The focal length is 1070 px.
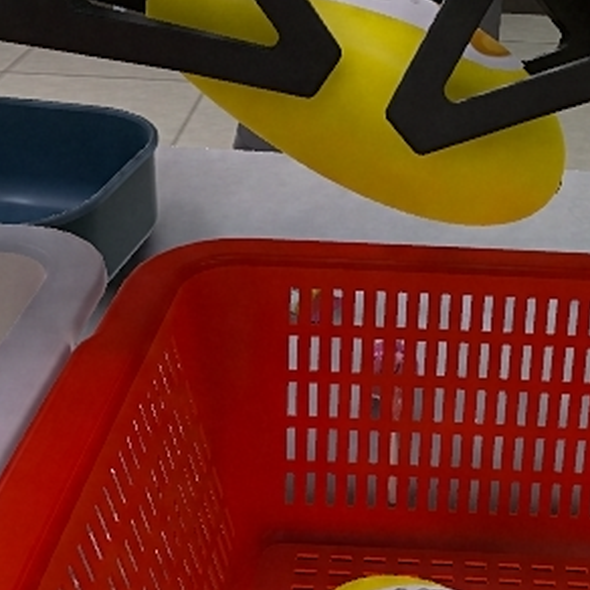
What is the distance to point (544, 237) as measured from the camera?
0.61 m

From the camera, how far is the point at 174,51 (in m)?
0.26

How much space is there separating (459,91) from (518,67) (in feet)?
0.08

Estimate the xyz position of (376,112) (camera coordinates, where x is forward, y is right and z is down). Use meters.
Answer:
(0.264, 0.021, -0.046)

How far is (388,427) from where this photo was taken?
0.38 meters

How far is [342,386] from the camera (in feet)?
1.23

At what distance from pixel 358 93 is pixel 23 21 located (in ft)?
0.26

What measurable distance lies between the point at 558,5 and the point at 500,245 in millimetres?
297

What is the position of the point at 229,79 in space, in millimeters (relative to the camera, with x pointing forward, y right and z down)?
(261, -16, -52)

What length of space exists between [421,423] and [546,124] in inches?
5.36

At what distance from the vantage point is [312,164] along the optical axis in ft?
0.94

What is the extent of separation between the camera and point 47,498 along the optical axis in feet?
0.84

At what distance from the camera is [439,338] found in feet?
1.20

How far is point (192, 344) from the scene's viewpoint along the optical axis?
358 millimetres

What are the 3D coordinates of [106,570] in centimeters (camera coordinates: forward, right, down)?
(27.1, -4.6, 6.8)

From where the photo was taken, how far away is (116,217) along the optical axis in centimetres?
53.9

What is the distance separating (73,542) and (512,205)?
0.14 meters
